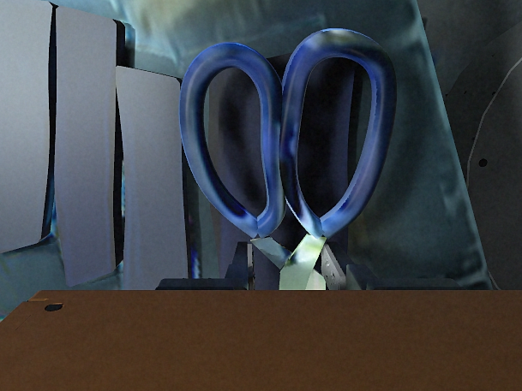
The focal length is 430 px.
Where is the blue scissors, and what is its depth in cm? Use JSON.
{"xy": [307, 53], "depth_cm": 17.4}
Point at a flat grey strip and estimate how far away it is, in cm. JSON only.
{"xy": [93, 234], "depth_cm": 22.3}
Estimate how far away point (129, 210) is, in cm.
22.0
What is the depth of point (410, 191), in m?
0.230
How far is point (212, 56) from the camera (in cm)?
17.5
